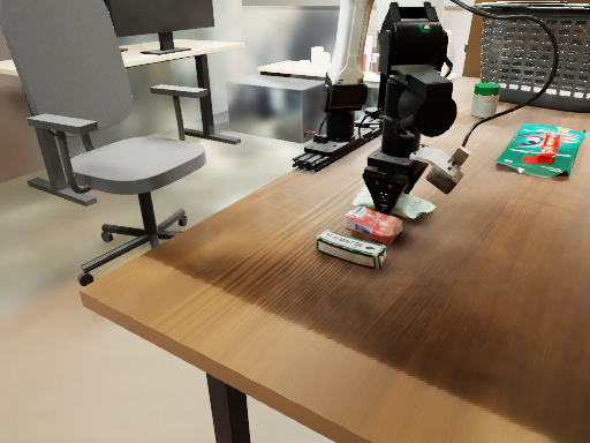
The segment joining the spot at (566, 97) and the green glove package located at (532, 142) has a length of 39.3 cm.
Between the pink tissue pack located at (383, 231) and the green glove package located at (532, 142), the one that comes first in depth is the pink tissue pack.
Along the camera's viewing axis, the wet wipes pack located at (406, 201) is 71.3 cm out.
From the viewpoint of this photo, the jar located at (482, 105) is 123.5 cm away.
